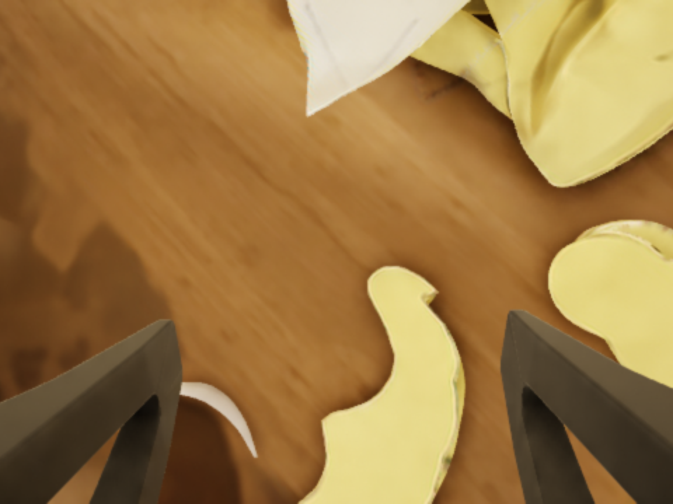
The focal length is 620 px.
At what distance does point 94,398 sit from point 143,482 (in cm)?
2.6

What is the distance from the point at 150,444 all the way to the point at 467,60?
210mm

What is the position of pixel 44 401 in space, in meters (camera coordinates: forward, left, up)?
(0.079, 0.037, -0.019)

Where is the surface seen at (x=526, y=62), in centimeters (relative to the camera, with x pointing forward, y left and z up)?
(24.7, -7.6, 7.6)

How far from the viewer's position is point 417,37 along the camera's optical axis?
215mm

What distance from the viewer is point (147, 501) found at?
0.343ft

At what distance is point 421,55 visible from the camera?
0.268 meters

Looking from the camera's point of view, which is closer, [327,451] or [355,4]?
[355,4]

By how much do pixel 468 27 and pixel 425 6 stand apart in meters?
0.046

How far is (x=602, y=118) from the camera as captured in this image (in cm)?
23.4

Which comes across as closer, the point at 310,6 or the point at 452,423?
the point at 310,6

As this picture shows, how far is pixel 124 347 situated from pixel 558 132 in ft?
0.622

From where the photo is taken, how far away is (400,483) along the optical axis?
0.258 m

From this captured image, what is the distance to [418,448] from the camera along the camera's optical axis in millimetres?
257

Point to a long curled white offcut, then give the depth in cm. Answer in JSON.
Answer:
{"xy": [226, 405], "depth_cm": 28.3}

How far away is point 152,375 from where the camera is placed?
10.5 centimetres

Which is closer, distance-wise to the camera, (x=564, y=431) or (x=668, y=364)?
(x=564, y=431)

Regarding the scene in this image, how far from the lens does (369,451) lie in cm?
26.2
